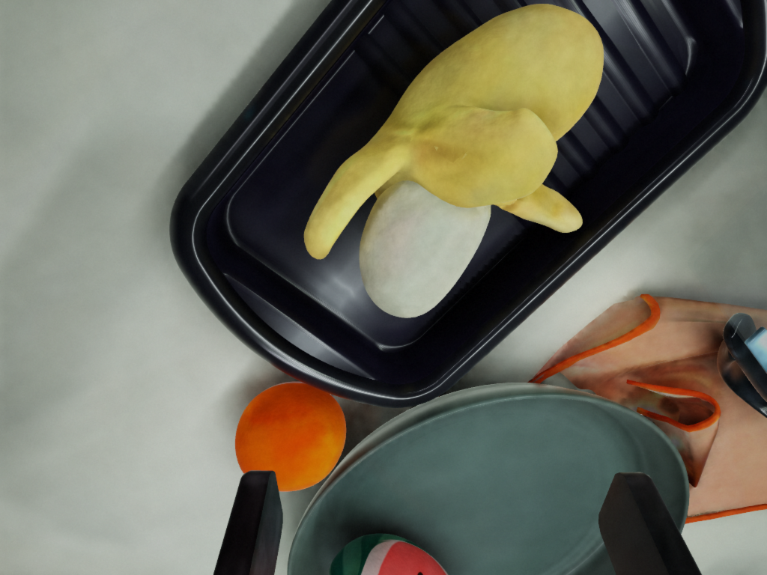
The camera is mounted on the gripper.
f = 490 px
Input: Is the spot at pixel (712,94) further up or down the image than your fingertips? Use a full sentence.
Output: In the image, the spot at pixel (712,94) appears further up.
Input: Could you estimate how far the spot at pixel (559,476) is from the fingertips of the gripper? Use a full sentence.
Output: The gap from the gripper tips to the spot at pixel (559,476) is around 0.238 m.
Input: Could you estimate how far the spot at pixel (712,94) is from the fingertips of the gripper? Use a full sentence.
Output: The gap from the gripper tips to the spot at pixel (712,94) is around 0.199 m.
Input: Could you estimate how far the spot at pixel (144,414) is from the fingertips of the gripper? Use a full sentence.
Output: The gap from the gripper tips to the spot at pixel (144,414) is around 0.201 m.
